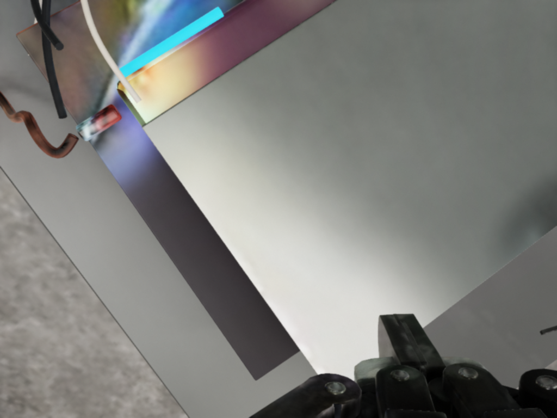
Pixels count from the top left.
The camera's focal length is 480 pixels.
If I'm looking through this camera, how far away is pixel (517, 81) in mm? Tell me briefly. Somewhere near 337 millimeters.
By what amount is pixel (465, 244) deeper than pixel (271, 240) in mm? Tell me briefly. Looks like 48 millimeters.
Quick one: depth of pixel (397, 209) in mm? Tell me briefly. Roughly 333 millimeters from the viewpoint.
Quick one: pixel (407, 362) or pixel (356, 91), which is farther out from the camera? Answer in a sentence. Pixel (356, 91) sits farther back.
I want to know how far pixel (475, 325) is from the camera. Use mm. Tell me briefly. Approximately 577 millimeters.
